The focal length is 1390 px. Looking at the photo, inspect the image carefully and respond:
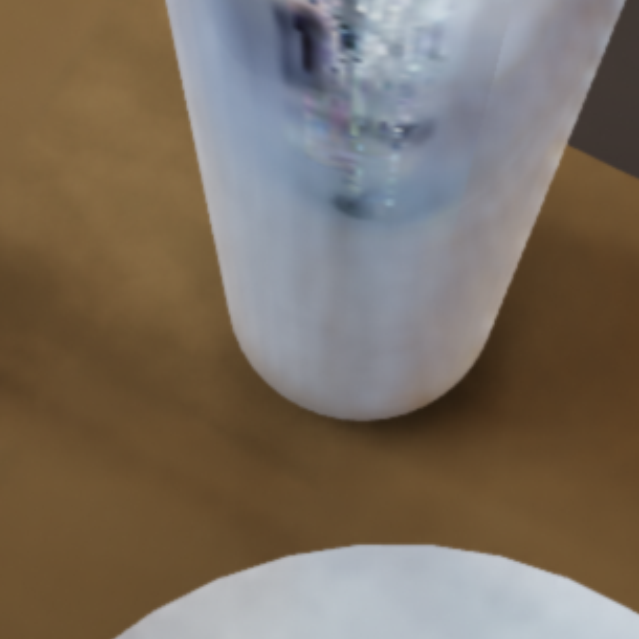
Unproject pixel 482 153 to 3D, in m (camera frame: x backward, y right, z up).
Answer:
(-0.142, 0.017, 0.017)

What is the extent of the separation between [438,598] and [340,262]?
10.7 centimetres

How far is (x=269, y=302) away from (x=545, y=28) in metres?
0.088

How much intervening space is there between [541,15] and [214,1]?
0.029 metres

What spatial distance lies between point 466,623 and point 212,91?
0.093 metres

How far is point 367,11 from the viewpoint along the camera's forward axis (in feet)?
0.369

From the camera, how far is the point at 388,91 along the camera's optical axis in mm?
125

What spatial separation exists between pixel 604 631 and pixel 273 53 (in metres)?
0.073

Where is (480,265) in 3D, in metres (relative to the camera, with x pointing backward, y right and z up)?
(-0.181, 0.021, 0.007)

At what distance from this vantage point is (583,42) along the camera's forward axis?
13.0 cm

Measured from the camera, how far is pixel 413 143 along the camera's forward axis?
0.136m

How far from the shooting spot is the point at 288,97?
132mm

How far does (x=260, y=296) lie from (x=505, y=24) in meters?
0.091

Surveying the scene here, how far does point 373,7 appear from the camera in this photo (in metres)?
0.112

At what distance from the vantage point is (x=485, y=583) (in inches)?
2.71

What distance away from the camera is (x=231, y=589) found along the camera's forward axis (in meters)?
0.073

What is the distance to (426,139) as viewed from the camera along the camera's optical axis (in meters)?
0.135

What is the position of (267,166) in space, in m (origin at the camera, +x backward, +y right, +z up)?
(-0.151, -0.006, 0.017)
